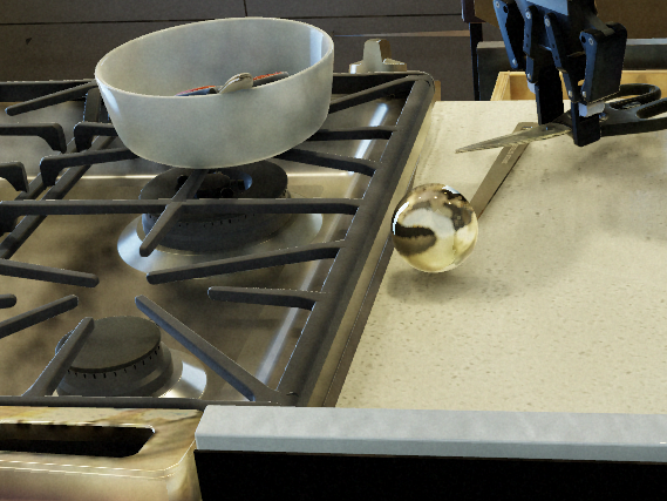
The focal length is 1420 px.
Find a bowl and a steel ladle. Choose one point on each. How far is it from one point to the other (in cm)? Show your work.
Bowl: pixel (288, 115), depth ≈ 101.7 cm
Steel ladle: pixel (423, 217), depth ≈ 92.7 cm
Gap across the image ≈ 12.2 cm
Depth gap = 101.7 - 92.7 = 9.0 cm
Straight-line distance = √(gap across the image² + depth gap²) = √(12.2² + 9.0²) = 15.2 cm
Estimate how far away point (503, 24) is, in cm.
111.1
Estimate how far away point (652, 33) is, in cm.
165.2
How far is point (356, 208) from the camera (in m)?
0.961
